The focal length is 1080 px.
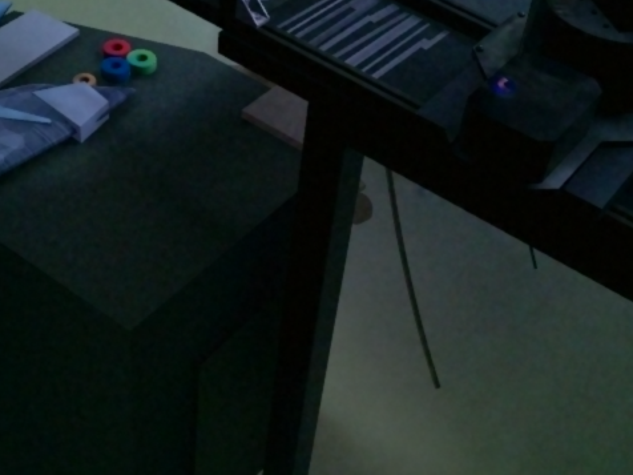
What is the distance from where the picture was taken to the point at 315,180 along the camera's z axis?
1.151 metres

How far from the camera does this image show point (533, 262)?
6.401 feet

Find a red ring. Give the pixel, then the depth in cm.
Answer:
(119, 47), 139.1 cm

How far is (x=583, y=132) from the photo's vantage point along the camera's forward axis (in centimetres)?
93.2

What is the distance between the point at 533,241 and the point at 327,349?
41.8 cm

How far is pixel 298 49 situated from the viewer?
103.7 centimetres

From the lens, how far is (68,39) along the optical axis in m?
1.402

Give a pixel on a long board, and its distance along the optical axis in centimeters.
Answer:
[4, 52], 136.2 centimeters

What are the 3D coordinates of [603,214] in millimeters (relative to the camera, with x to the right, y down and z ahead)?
(241, -19, 913)

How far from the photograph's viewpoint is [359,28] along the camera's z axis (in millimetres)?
1109

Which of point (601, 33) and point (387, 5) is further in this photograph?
point (387, 5)

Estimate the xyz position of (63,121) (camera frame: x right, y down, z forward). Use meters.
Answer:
(-0.295, -0.135, 1.261)

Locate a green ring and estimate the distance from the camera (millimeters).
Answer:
(137,61), 1363 millimeters

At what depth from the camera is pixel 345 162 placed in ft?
3.680

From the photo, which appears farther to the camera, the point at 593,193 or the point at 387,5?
the point at 387,5

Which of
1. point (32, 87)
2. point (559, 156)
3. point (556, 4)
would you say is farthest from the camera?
point (32, 87)

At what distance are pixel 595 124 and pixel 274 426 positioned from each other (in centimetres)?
69.5

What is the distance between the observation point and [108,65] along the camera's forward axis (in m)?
1.351

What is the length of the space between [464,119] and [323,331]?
1.618 feet

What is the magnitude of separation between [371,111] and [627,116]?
9.09 inches

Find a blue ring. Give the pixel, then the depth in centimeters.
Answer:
[113, 72], 134.2 centimeters
